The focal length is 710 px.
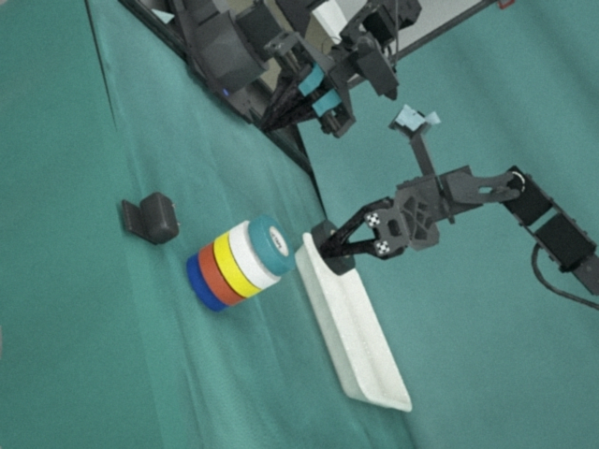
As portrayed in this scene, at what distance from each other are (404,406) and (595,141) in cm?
60.7

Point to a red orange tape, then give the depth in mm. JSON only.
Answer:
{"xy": [226, 296], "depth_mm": 780}

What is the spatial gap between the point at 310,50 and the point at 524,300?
0.654m

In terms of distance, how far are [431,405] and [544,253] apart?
342 mm

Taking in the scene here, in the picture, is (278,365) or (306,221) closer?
(278,365)

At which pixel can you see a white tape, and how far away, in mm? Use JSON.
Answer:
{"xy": [255, 270], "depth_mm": 763}

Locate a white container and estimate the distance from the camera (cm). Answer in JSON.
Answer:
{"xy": [343, 340], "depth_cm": 106.0}

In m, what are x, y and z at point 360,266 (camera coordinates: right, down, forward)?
(0.123, 0.083, 1.422)

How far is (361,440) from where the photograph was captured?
1.029 meters

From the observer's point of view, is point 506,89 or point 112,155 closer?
point 112,155

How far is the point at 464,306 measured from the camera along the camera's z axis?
132.2 centimetres

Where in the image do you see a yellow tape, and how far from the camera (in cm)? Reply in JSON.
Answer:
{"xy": [229, 260], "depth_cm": 76.8}

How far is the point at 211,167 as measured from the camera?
3.405ft

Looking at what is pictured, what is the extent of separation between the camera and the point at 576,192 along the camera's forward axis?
1.299 metres

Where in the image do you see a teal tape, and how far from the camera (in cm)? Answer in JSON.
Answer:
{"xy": [274, 256], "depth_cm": 76.4}

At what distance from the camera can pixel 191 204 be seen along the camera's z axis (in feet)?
2.975

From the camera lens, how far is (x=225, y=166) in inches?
43.20

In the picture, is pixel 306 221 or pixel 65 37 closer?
pixel 65 37

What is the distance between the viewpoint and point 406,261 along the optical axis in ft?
4.594

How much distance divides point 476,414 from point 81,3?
91.9 centimetres

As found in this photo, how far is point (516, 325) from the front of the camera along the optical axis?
4.167ft

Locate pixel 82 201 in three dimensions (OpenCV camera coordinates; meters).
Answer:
(-0.235, -0.025, 0.769)
